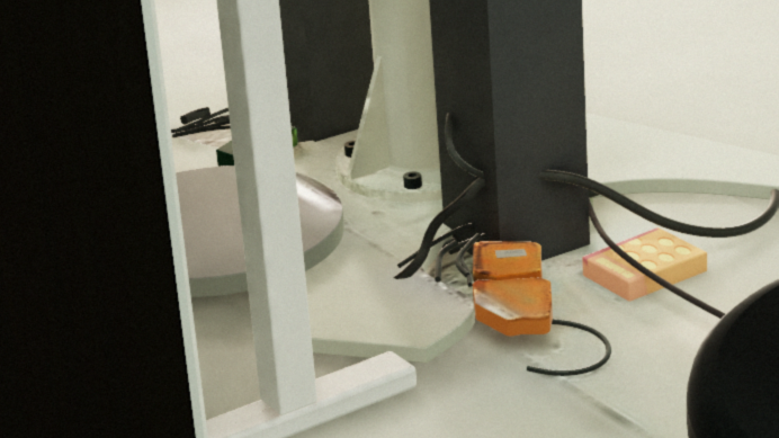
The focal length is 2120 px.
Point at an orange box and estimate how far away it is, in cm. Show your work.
Pixel: (520, 284)
Edges: (472, 288), (551, 288)
Size in pixels = 551 − 472 = 79 px
Actual size ≈ 9.7 cm
Distance from the camera = focal length × actual size ÷ size in pixels = 2120 × 9.7 ÷ 79 = 260.3 cm
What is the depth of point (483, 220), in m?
2.76
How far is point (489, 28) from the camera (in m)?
2.61
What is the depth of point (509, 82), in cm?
265.5
